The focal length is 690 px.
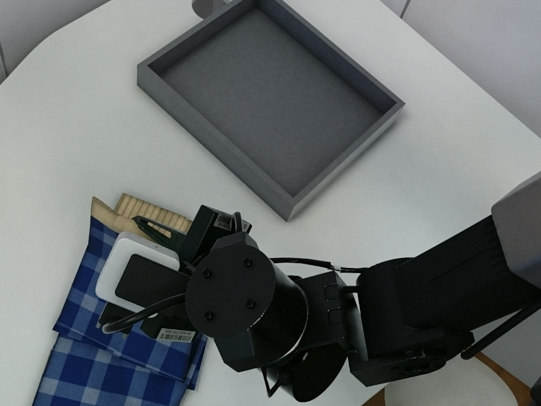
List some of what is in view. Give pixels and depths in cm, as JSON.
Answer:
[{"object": "box", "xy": [316, 111], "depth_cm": 85.0}]

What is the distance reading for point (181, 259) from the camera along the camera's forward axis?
50.1 cm

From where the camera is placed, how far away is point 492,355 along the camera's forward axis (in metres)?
1.480

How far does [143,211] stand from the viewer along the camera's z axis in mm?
742

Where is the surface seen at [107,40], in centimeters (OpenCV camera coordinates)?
(-20.0, -19.8, 84.7)

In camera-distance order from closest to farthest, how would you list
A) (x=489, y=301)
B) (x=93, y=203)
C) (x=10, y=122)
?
1. (x=489, y=301)
2. (x=93, y=203)
3. (x=10, y=122)

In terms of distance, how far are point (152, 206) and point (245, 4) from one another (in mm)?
304

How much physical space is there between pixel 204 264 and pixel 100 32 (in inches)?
21.20

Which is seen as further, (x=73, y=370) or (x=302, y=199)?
(x=302, y=199)

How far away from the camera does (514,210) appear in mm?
362

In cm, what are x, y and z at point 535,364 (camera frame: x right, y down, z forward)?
(54.4, 33.1, 140.3)

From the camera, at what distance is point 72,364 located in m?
0.657

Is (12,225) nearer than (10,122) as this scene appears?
Yes

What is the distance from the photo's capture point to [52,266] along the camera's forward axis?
0.706 metres

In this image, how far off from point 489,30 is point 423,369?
0.615m

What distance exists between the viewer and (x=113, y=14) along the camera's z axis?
0.867 meters

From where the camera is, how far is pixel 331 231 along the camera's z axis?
0.783 metres

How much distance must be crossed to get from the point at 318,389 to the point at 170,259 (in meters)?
0.131
